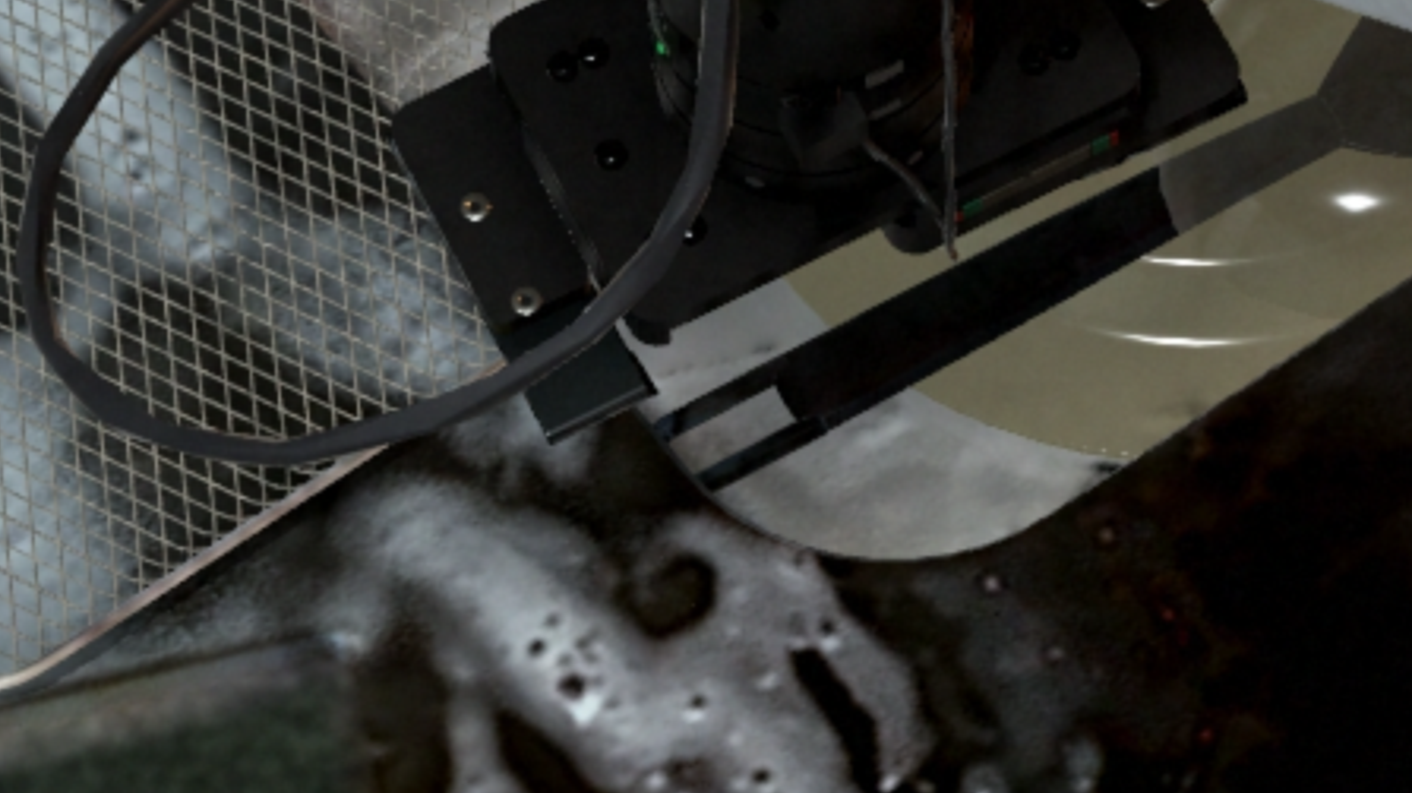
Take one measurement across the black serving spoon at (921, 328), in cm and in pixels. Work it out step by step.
Physical size ≈ 2.0 cm
Edges: (901, 290), (943, 368)
Apparent size = √((943 - 901)² + (368 - 290)²) = 89 px
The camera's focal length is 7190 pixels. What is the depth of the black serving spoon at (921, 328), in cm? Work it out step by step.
Depth = focal length × physical size / apparent size = 7190 × 2.0 / 89 = 161.6 cm
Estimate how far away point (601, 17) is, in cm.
128.4
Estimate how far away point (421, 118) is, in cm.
129.9
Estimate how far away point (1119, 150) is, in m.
1.30
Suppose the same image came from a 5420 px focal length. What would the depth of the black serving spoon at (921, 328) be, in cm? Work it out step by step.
Depth = focal length × physical size / apparent size = 5420 × 2.0 / 89 = 121.8 cm
